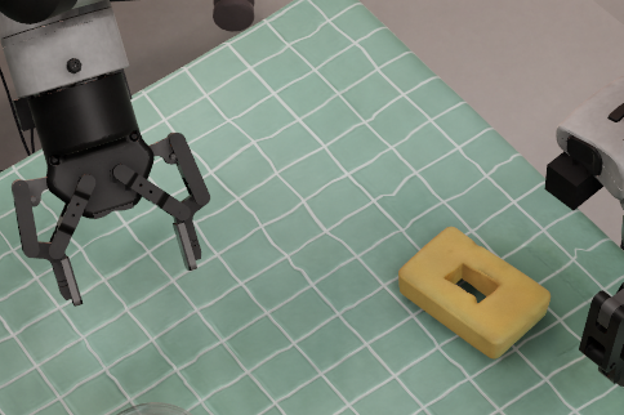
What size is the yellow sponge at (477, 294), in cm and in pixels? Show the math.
True span: about 11.3 cm
Edges: (418, 251), (527, 331)
Span in pixels = sqrt((527 - 418)^2 + (331 - 251)^2) = 135 px
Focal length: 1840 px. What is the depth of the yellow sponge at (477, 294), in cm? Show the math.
Distance = focal length * true span / span in pixels = 1840 * 11.3 / 135 = 154.0 cm
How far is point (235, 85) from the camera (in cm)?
167.5
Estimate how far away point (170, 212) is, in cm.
139.9
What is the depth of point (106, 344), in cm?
152.7
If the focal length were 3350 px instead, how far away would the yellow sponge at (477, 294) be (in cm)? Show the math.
Distance = focal length * true span / span in pixels = 3350 * 11.3 / 135 = 280.4 cm
